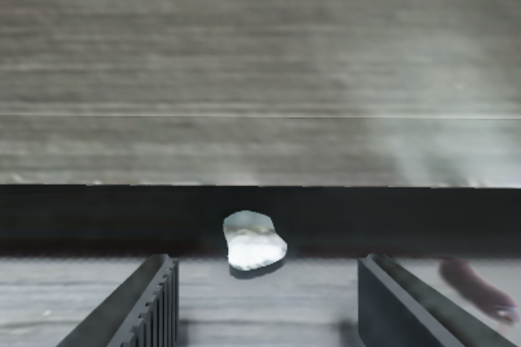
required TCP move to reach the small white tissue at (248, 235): 0.5cm to the left, 0.2cm up, 4.7cm forward
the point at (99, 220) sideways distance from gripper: 7.9cm to the left
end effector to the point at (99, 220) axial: 7.6cm
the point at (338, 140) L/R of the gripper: right
